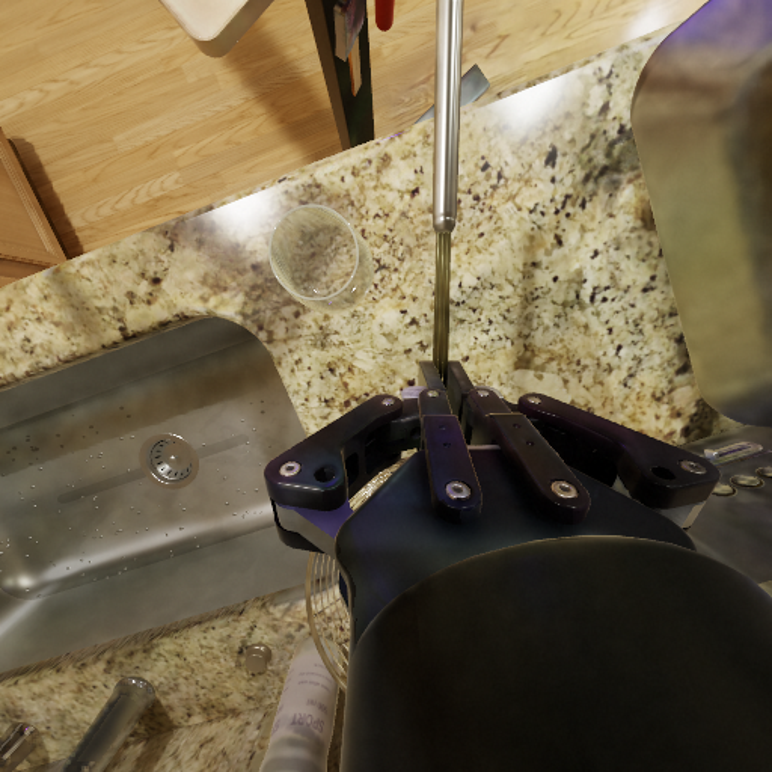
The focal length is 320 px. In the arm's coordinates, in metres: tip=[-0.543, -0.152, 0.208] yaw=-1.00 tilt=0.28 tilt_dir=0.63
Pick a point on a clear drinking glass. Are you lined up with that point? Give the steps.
Clear drinking glass: at (311, 254)
Spot straight below the gripper: (413, 351)
Offset right in the picture ≈ -0.109 m
Offset up in the picture ≈ 0.103 m
Picture right, in the arm's axes = (cos(yaw), sin(yaw)) = (cos(-1.00), sin(-1.00)) = (0.540, -0.841)
Picture up, in the arm's axes = (-sin(yaw), cos(yaw)) = (0.841, 0.540)
Move = offset right · picture right + offset up · picture up = -0.109 · (0.540, -0.841) + 0.103 · (0.841, 0.540) = (0.028, 0.147) m
Target = tip + move = (-0.543, -0.152) + (0.028, 0.147) = (-0.515, -0.005) m
Distance to move = √(0.028² + 0.147²) = 0.150 m
Lined up (within 0.02 m)? 0.150 ≥ 0.02, so no
